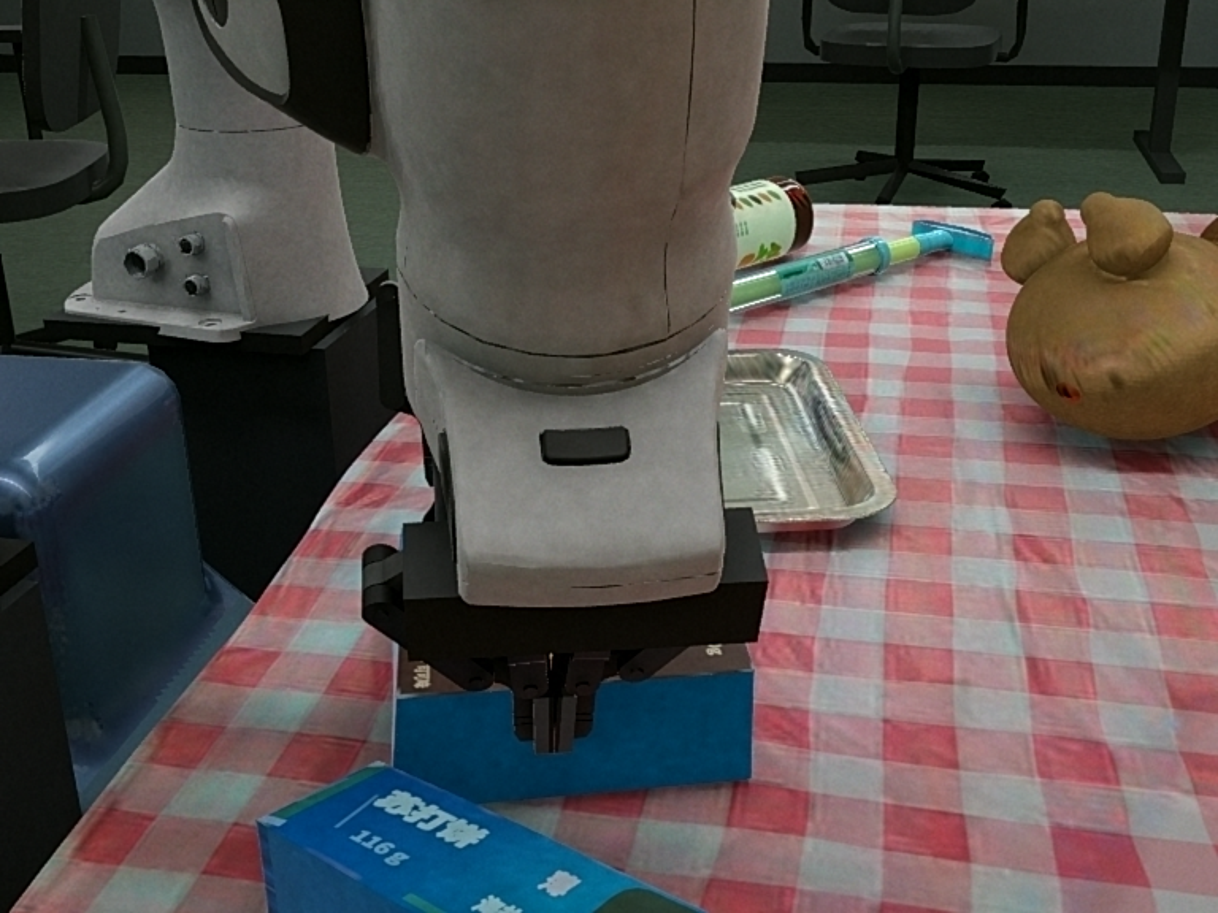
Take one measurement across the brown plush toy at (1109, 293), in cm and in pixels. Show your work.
Actual size ≈ 13.7 cm
Edges: (1109, 193), (1109, 437)
Size in the image = 437 - 193 = 244 px
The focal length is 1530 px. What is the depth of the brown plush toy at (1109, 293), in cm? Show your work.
Distance from the camera = focal length × actual size / size in the image = 1530 × 13.7 / 244 = 85.9 cm
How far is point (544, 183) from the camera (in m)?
0.330
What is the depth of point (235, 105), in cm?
105.1
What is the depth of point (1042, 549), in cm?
77.7
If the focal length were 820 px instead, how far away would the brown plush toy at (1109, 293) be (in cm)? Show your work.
Distance from the camera = focal length × actual size / size in the image = 820 × 13.7 / 244 = 46.0 cm
